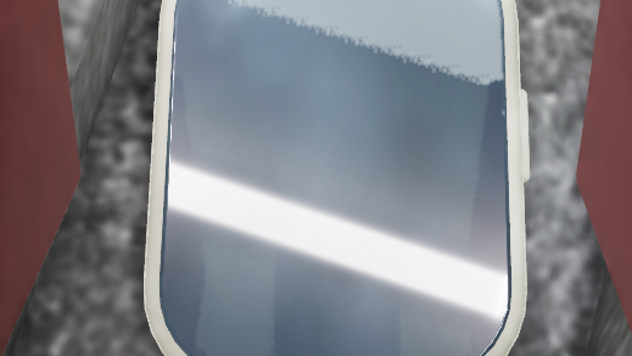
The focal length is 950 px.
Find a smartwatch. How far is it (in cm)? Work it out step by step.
Position in the image: (397, 190)
Edge pixels: (151, 165), (529, 173)
Span in pixels = sqrt((529 - 151)**2 + (173 - 165)**2) = 378 px
Physical span ~ 3.8 cm
Distance from the camera = focal length * physical span / span in pixels = 950 * 3.8 / 378 = 9.6 cm
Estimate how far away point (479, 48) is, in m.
0.10
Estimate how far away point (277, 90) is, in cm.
9.7
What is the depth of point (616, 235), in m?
0.07
